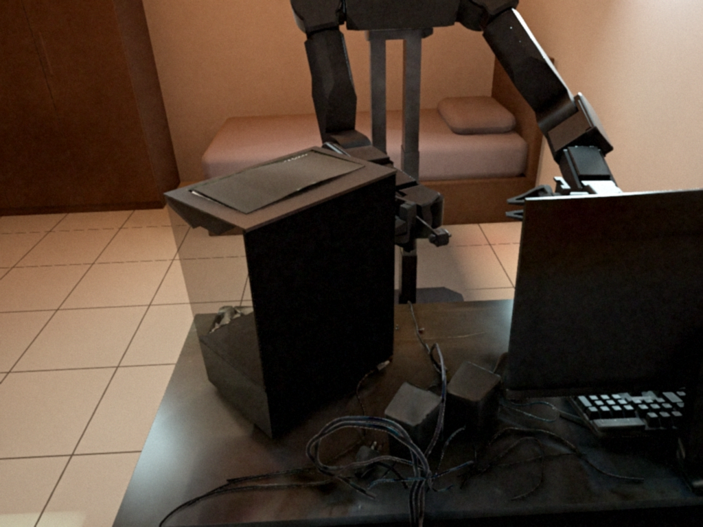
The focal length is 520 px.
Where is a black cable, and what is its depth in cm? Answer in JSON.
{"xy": [444, 371], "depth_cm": 75.6}
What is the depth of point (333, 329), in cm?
85.8
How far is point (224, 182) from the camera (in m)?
0.793
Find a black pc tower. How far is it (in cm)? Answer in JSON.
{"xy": [266, 275], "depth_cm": 71.5}
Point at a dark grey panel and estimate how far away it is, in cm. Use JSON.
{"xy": [242, 186], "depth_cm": 78.0}
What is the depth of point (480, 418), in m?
0.826
